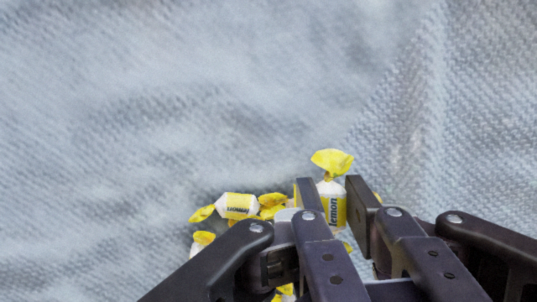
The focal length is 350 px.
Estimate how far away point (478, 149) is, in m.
0.22
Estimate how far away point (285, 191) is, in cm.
21.9
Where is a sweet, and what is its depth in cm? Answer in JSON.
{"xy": [277, 197], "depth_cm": 20.6}
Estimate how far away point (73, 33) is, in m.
0.19
